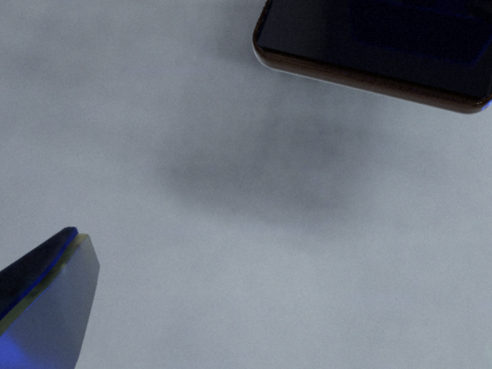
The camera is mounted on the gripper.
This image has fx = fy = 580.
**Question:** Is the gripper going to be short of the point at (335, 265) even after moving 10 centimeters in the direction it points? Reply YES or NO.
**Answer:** NO

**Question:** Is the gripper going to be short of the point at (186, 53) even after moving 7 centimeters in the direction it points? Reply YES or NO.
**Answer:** YES

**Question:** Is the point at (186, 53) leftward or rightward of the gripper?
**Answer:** Left

